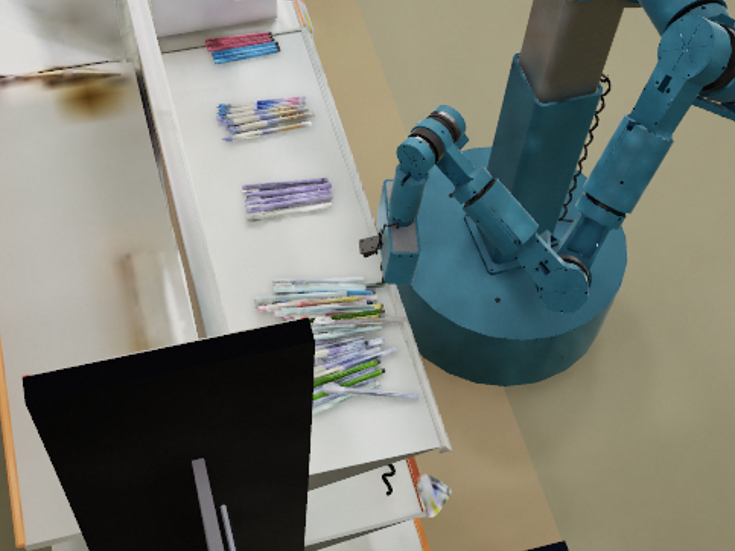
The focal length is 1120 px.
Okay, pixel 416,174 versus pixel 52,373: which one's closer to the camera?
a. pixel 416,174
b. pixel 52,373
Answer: b
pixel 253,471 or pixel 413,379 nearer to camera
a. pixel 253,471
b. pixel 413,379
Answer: a
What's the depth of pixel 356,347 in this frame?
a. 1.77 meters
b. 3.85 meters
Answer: a
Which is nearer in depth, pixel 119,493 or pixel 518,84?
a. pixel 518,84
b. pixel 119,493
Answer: b
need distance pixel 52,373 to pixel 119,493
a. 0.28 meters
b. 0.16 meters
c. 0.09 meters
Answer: a
